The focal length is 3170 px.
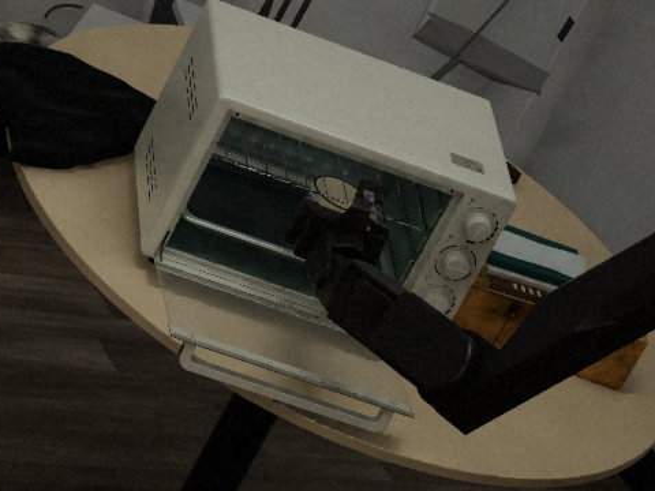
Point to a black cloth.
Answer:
(71, 130)

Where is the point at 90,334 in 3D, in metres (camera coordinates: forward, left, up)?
(5.352, 0.400, -0.151)

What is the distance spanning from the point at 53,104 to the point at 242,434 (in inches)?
22.62

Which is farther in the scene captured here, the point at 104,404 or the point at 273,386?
the point at 104,404

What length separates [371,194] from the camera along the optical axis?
3962 mm

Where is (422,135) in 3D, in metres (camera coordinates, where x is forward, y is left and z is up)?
(4.097, -0.123, 0.142)

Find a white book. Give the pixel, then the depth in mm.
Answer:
[498, 272], 4255 mm

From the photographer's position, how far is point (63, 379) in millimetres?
5199

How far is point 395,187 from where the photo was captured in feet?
14.050

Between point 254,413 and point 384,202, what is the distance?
1.682 ft

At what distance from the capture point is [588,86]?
5.935 meters

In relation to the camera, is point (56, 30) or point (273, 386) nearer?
point (273, 386)

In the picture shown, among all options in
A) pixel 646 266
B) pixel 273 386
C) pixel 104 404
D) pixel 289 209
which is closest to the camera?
pixel 646 266

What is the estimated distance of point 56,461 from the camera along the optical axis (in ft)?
16.390

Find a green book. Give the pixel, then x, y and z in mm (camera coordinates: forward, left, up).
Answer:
(532, 272), at (4273, -277, -36)

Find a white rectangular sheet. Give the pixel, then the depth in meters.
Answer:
(516, 246), 4.308 meters

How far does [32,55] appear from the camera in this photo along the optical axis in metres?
4.356

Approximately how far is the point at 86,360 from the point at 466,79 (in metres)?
1.115

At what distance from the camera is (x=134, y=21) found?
17.453 feet

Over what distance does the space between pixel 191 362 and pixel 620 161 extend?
2.109 meters

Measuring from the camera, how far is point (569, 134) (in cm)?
596.7
